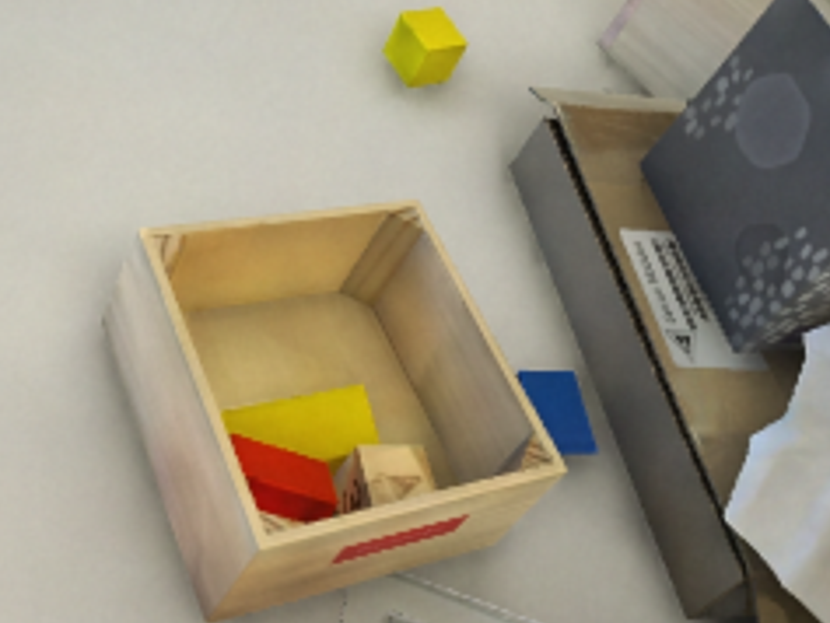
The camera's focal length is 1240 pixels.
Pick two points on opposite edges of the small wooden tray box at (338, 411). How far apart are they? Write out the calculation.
True size: about 14.3 cm
Endpoints: (271, 214), (393, 569)
Apparent size = sqrt((393 - 271)^2 + (569 - 214)^2) = 375 px
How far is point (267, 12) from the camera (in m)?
0.692
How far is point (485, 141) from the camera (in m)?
0.676
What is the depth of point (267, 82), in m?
0.651
